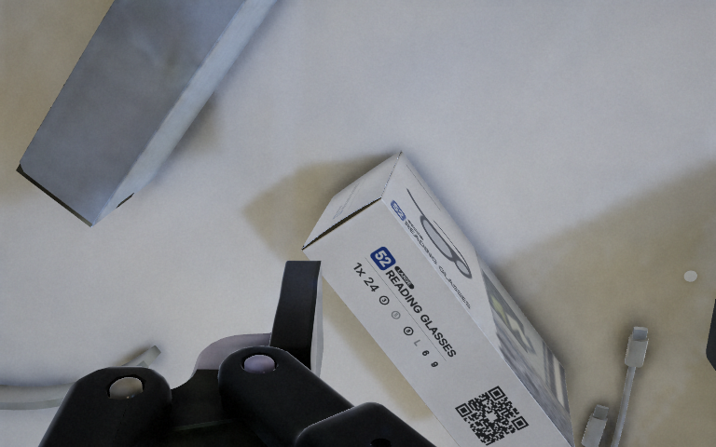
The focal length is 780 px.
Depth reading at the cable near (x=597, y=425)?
48.9 cm
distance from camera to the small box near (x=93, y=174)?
41.1 cm
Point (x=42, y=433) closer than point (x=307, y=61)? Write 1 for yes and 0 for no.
0
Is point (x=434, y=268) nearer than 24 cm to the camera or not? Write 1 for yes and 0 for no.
0
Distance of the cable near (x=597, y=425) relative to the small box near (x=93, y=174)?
33.5 cm
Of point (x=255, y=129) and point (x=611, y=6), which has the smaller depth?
point (x=611, y=6)
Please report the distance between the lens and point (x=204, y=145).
47.8 cm
